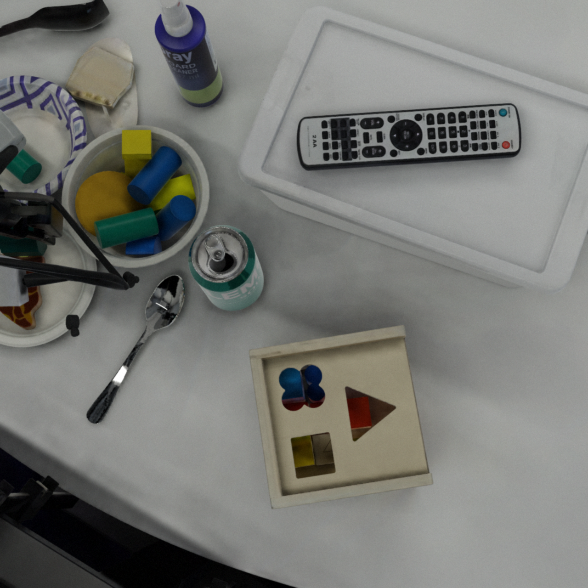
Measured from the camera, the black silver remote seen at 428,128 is 78.0cm away.
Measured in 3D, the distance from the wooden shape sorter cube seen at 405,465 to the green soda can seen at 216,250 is 26.3cm.
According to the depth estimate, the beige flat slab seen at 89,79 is 95.7cm from the camera.
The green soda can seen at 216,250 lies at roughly 79.5cm from the camera.
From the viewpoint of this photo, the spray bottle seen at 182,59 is 83.7cm away.
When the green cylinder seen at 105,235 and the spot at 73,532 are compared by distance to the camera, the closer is the green cylinder seen at 105,235.
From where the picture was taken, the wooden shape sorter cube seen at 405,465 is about 73.3cm away.
